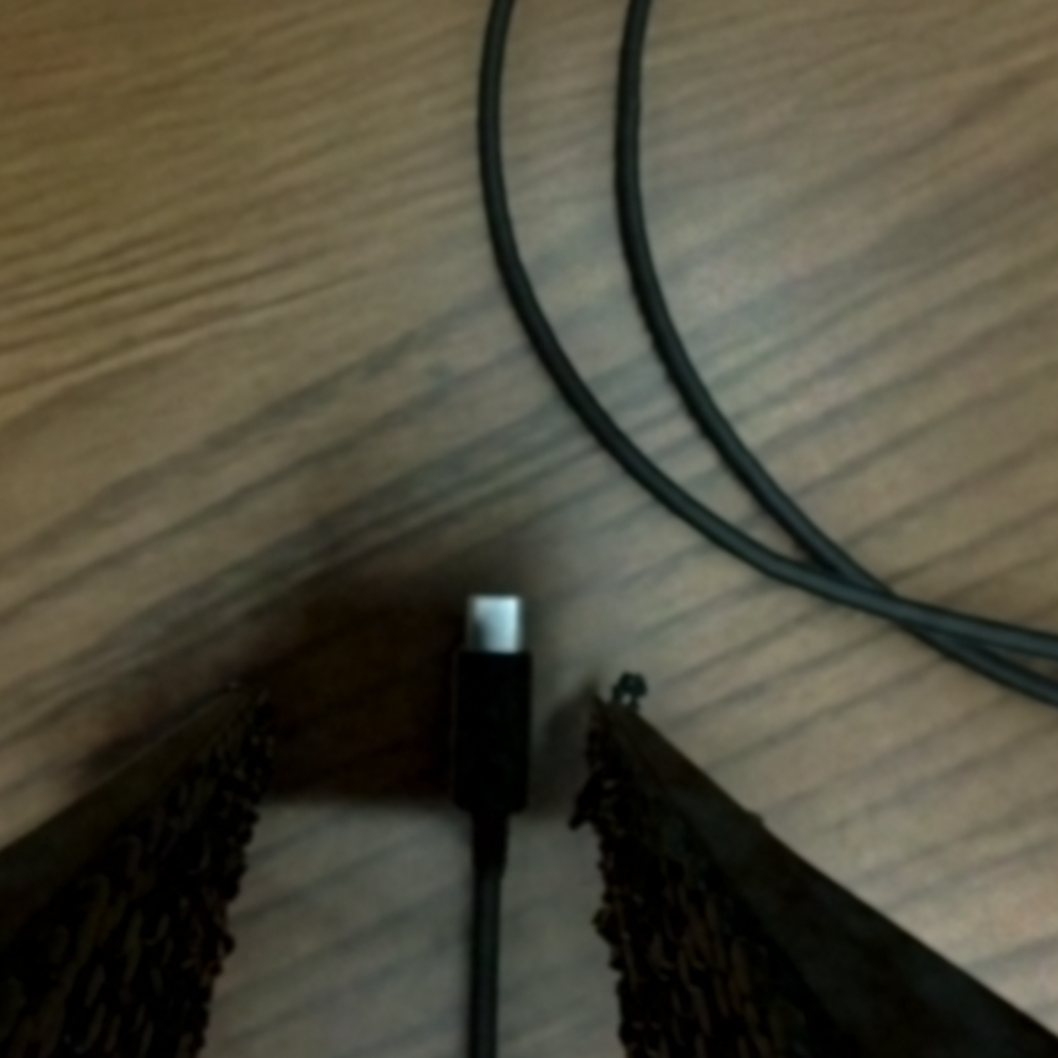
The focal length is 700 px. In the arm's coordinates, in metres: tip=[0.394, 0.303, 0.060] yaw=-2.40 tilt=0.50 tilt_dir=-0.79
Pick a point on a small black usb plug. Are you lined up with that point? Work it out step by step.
Small black usb plug: at (489, 691)
Spot straight below the gripper: (431, 707)
Offset right in the image ≈ 0.008 m
Offset up in the image ≈ 0.005 m
Image right, in the arm's axes = (cos(yaw), sin(yaw)) = (cos(-2.40), sin(-2.40)) = (-0.737, -0.675)
Image up, in the arm's axes = (-sin(yaw), cos(yaw)) = (0.675, -0.737)
Move = offset right * image right + offset up * image up = 0.008 * (-0.737, -0.675) + 0.005 * (0.675, -0.737) = (-0.003, -0.009) m
Goal = tip + move = (0.394, 0.303) + (-0.003, -0.009) = (0.391, 0.294) m
Distance to move = sqrt((-0.003)^2 + (-0.009)^2) = 0.009 m
Lined up (within 0.02 m)? 0.009 < 0.02, so yes
